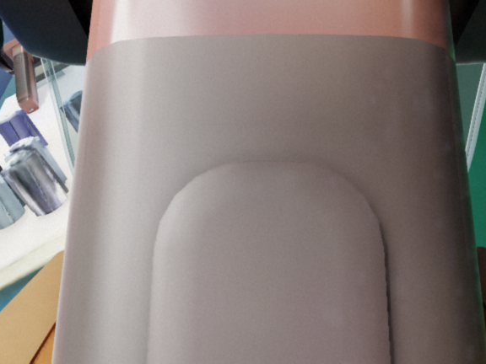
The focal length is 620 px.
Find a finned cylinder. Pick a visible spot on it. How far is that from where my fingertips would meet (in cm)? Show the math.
Where the fingertips would meet: at (274, 307), depth ≈ 6.6 cm
Finned cylinder: at (49, 195), depth ≈ 70.8 cm
Ahead = object depth - fingertip depth = 70.8 - 6.6 = 64.2 cm
Right of the fingertips ≈ -25.4 cm
Down from the fingertips ≈ 0.1 cm
Distance = √(ahead² + right² + down²) = √(64.2² + (-25.4)² + 0.1²) = 69.0 cm
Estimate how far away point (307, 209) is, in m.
0.039
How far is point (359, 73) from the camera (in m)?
0.044
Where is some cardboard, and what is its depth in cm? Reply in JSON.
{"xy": [18, 269], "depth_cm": 64.4}
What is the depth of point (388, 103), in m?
0.043
